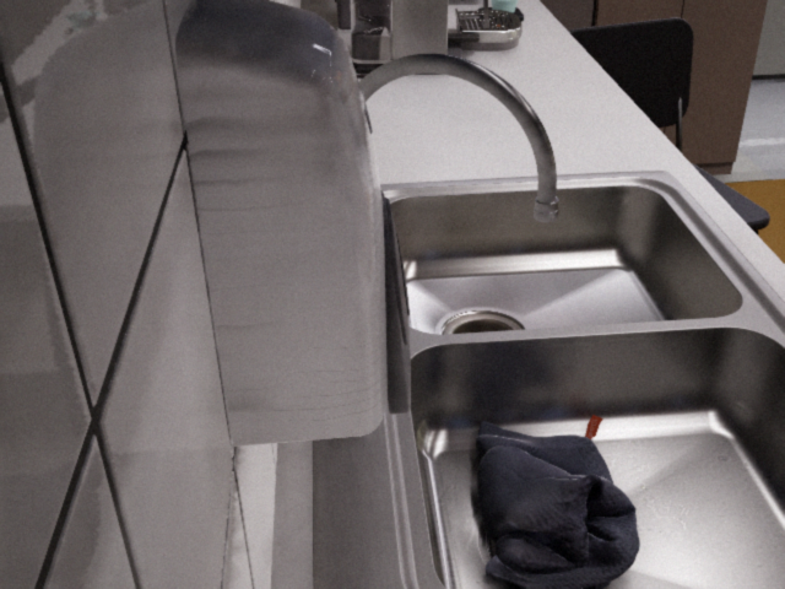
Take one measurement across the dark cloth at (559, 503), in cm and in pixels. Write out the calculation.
Real size ~ 15.2 cm
Edges: (479, 508), (630, 500)
Size in pixels = sqrt((630 - 479)**2 + (508 - 500)**2) = 151 px
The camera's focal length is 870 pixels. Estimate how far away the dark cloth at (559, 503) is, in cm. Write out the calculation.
Distance = focal length * real size / size in pixels = 870 * 15.2 / 151 = 87.6 cm
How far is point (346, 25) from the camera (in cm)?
208.1
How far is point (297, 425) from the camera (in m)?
0.512
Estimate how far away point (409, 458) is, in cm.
81.4
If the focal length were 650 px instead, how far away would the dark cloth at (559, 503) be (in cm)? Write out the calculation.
Distance = focal length * real size / size in pixels = 650 * 15.2 / 151 = 65.4 cm
